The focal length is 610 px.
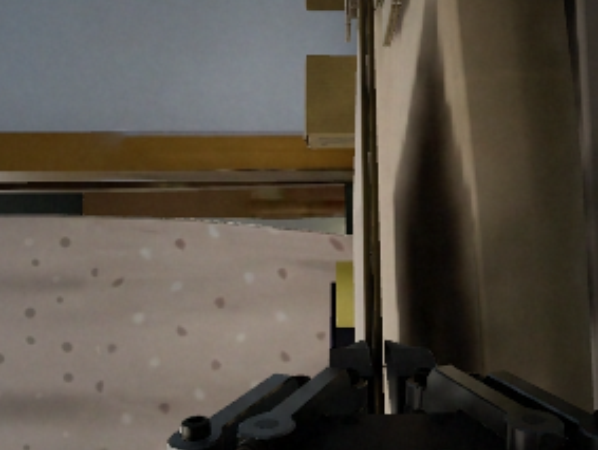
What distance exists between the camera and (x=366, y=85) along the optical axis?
0.254 metres

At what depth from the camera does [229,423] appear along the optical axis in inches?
4.77

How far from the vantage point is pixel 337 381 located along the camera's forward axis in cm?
14.4

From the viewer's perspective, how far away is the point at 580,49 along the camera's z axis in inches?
9.27

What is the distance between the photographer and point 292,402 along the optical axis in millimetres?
130

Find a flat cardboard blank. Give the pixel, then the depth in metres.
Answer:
(364, 201), 0.235 metres

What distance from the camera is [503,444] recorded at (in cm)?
11.9

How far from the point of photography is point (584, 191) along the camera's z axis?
23.2cm

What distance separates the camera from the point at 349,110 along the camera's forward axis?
0.929m
